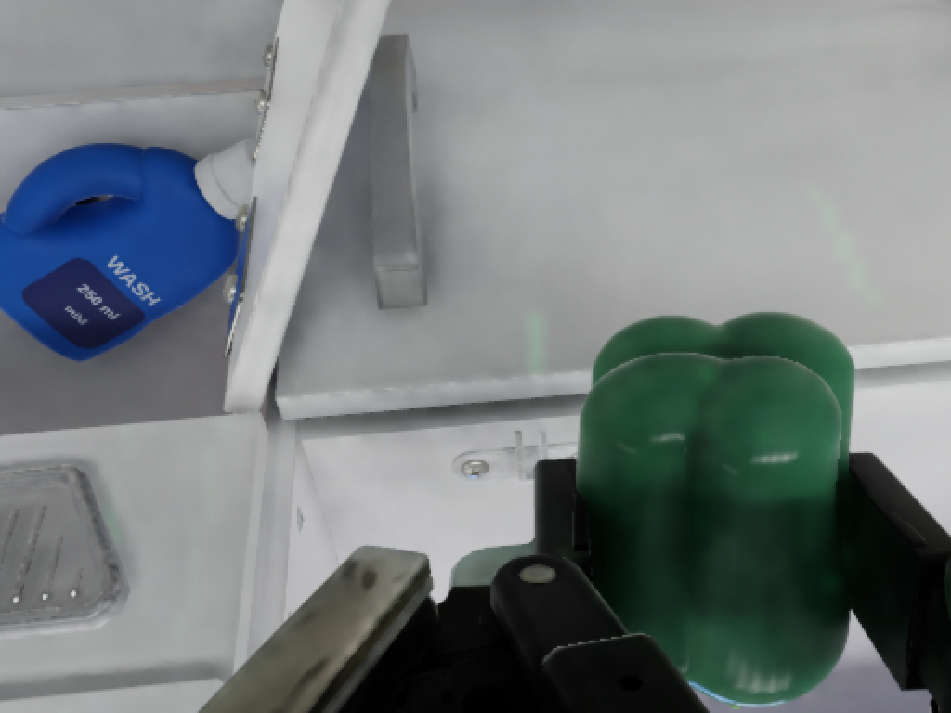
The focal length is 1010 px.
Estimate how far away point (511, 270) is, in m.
0.29
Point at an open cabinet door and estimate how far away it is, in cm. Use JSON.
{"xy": [357, 4], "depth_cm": 19.0}
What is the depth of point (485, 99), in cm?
35.2
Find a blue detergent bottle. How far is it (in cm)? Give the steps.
Location: (58, 266)
Edge pixels: (45, 159), (150, 323)
Size in pixels = √((150 - 45)² + (323 - 159)²) = 195 px
True size ≈ 7.4 cm
Depth = focal length × true size / size in pixels = 1010 × 7.4 / 195 = 38.3 cm
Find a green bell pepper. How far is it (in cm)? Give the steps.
Location: (697, 559)
Edge pixels: (709, 698), (718, 324)
Size in pixels = √((718 - 709)² + (698 - 324)²) = 374 px
True size ≈ 5.7 cm
Depth = focal length × true size / size in pixels = 1010 × 5.7 / 374 = 15.4 cm
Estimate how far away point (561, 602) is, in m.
0.12
